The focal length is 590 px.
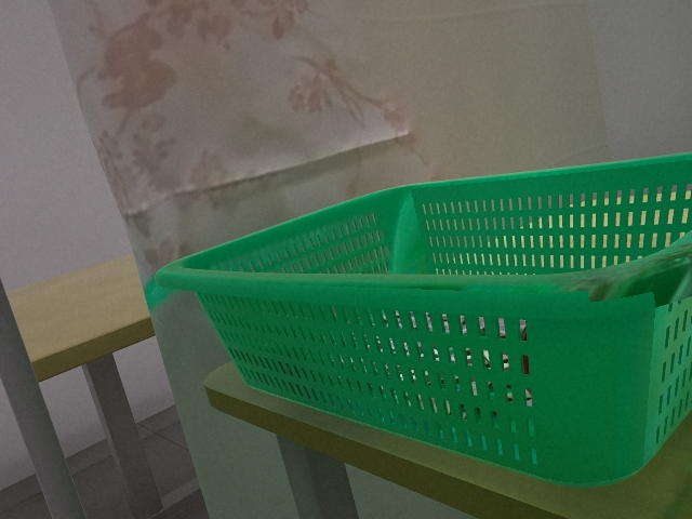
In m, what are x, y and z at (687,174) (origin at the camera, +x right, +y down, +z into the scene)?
(0.208, -0.052, 0.357)

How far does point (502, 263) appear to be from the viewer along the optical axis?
0.469 m

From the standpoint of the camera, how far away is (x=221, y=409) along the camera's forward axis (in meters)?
0.431

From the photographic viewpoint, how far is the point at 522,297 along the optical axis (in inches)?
6.83

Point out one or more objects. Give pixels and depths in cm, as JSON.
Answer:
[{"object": "green plastic basket", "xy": [588, 351], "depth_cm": 19.0}]

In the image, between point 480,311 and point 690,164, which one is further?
point 690,164

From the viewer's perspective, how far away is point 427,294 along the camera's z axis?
0.203 meters

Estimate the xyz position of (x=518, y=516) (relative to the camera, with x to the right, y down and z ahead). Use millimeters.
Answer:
(68, 101, 230)

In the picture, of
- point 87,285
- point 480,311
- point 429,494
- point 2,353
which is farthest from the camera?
point 87,285

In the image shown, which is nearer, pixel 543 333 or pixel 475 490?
pixel 543 333

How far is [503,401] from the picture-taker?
8.78 inches

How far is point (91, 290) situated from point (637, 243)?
1.024 meters

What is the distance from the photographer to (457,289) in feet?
0.635

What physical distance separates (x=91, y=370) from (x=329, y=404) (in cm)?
139.4

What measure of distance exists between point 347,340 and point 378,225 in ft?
0.868

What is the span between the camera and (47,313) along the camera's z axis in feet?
3.248

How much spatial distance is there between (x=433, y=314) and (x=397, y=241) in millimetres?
313

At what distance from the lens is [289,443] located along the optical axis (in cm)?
45.0
